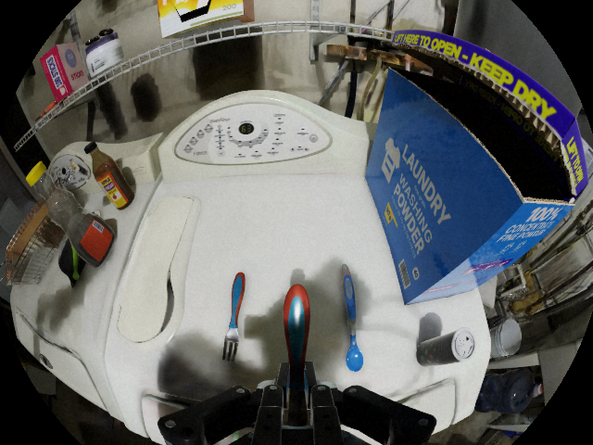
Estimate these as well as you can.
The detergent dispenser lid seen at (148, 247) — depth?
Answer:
The detergent dispenser lid seen at (148, 247) sits about 33.7 cm away.
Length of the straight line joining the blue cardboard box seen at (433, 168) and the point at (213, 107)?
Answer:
Just about 41.4 cm.
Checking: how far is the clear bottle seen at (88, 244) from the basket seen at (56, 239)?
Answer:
Somewhere around 26.4 cm.
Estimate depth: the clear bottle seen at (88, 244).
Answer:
27.0 cm or so.
